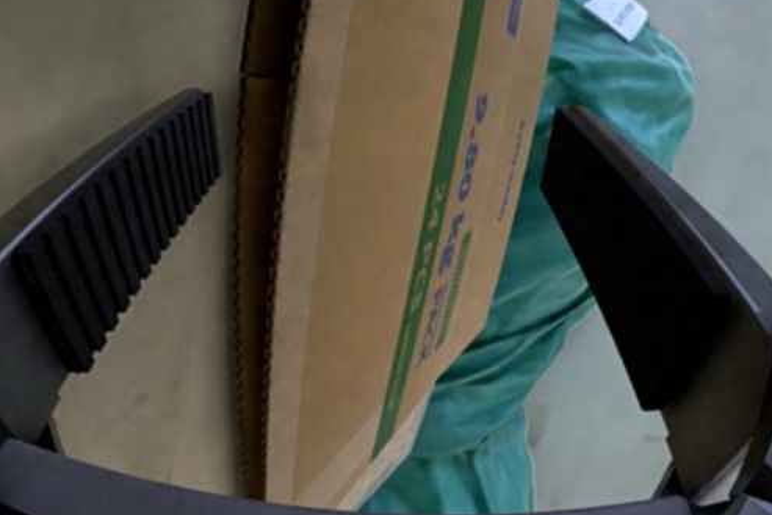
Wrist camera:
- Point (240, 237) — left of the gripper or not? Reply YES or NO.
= YES.
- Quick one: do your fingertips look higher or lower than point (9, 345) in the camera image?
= Higher.
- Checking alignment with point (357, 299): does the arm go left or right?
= left
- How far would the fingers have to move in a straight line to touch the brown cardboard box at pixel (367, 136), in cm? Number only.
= 7.2
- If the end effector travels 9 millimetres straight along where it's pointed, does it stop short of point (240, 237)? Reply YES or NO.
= YES.
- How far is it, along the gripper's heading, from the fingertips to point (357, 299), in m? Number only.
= 0.060
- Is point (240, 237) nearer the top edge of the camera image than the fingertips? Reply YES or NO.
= NO.
